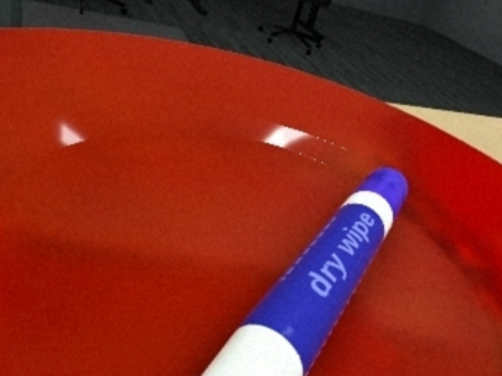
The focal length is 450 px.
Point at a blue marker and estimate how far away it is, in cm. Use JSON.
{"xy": [281, 322], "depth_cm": 9.0}
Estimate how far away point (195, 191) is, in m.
0.153
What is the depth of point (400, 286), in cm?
14.2
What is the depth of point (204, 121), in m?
0.191
